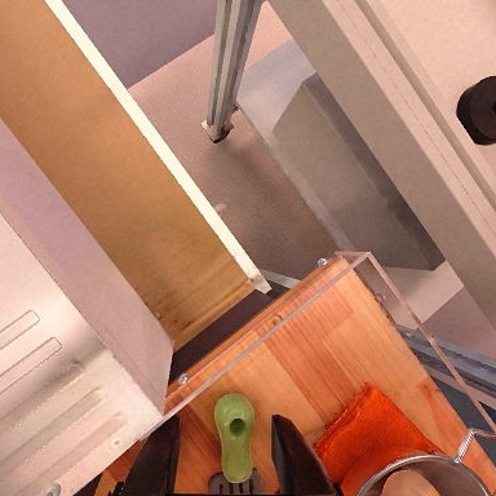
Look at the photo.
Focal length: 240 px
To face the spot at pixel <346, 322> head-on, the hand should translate 8.1 centimeters right and 5.8 centimeters up.
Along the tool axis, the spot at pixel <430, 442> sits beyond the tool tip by 2.3 centimeters.
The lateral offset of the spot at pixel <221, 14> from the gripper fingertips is 0.2 centimeters left.
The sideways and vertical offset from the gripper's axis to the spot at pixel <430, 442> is 13.9 centimeters right and 2.4 centimeters down.
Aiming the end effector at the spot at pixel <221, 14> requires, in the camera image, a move up.
